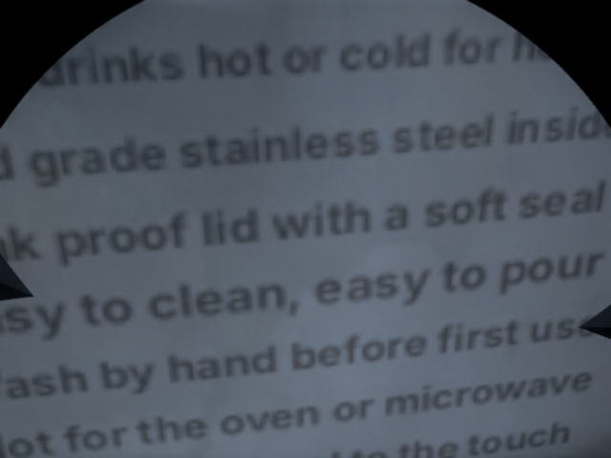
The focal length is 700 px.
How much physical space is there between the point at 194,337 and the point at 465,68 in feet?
0.130

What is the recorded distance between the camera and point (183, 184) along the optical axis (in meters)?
0.068

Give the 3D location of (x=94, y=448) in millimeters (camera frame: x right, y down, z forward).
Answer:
(-24, 25, 80)

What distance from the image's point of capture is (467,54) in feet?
0.220

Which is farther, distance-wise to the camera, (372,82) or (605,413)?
(605,413)

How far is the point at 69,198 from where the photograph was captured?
6.7cm

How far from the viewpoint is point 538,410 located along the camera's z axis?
0.289 feet

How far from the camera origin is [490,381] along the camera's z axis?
8.5 centimetres

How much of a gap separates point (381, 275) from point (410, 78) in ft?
0.070

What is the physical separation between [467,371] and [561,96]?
0.034 metres

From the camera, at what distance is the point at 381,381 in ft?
0.269

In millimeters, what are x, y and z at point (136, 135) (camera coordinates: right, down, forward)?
(-16, -9, 65)

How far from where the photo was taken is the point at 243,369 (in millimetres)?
78

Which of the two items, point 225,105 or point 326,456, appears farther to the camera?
point 326,456

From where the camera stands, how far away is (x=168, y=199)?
0.069 meters

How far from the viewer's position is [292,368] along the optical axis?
0.079m

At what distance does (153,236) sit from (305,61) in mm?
23

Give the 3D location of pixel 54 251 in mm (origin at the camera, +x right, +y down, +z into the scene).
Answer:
(-25, 2, 69)

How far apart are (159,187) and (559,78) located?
1.61 inches

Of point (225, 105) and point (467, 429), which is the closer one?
point (225, 105)
